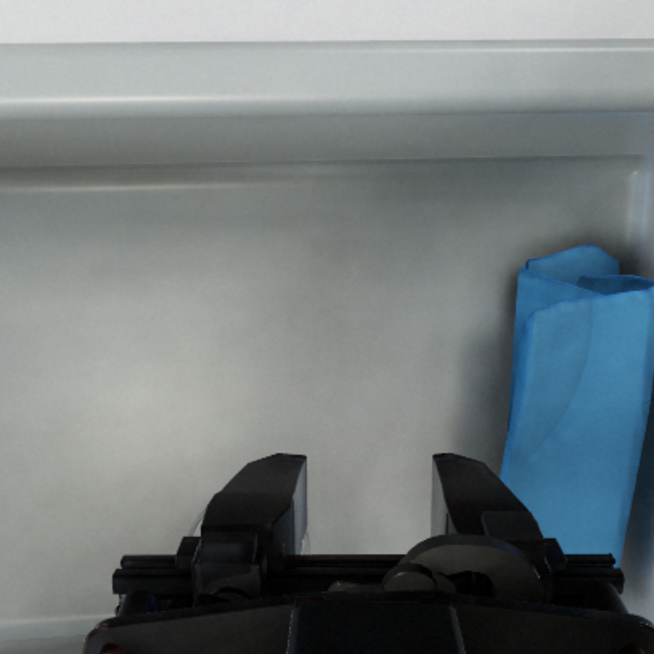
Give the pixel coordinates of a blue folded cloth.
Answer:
(606,397)

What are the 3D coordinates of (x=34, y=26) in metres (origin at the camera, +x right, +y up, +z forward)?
(-0.051, 0.052, 0.156)

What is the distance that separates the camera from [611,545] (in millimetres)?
230

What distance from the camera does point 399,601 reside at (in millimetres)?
139

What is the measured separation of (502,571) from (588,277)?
0.110 metres

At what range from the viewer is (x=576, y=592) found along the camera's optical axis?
157 mm

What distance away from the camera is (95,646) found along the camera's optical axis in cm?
14.3

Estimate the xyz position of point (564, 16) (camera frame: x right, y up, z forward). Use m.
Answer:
(0.044, 0.057, 0.161)

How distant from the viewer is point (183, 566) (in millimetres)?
163

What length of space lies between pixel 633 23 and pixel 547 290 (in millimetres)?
81

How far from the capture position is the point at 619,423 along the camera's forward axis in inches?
8.55

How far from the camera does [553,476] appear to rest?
224mm

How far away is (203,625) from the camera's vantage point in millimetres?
141

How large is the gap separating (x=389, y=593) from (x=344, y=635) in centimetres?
1.5
